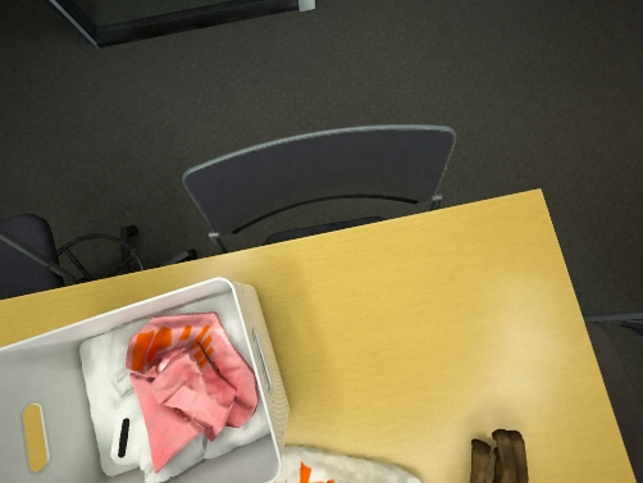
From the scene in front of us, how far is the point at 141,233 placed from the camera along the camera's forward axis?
1.628 m

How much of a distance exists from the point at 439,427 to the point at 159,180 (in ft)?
5.861

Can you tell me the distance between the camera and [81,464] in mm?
493

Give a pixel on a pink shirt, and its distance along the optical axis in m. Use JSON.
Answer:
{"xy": [201, 370], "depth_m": 0.472}

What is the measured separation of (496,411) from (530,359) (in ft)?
0.397

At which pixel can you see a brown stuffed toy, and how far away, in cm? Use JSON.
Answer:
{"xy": [510, 440], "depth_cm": 47.9}

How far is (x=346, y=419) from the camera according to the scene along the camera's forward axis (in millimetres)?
542

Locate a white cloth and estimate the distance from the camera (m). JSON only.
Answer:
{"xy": [106, 387], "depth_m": 0.534}

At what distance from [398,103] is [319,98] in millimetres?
482

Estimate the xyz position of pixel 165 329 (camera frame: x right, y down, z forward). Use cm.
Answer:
(-27.3, 15.5, 49.6)

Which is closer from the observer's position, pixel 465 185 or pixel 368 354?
pixel 368 354

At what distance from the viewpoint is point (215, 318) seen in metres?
0.498

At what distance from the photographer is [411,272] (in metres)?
0.576

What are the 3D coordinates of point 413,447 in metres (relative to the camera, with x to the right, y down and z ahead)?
(0.172, 0.388, 0.533)

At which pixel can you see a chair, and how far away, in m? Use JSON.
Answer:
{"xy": [382, 162], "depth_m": 0.535}

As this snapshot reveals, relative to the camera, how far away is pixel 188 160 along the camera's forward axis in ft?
5.519

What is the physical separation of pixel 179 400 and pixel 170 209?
4.656 ft

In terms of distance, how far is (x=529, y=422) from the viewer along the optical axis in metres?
0.535

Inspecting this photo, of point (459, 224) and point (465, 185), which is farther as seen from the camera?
point (465, 185)

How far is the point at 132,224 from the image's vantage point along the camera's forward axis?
5.369 ft

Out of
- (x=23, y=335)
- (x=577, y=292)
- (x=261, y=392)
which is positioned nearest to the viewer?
(x=261, y=392)
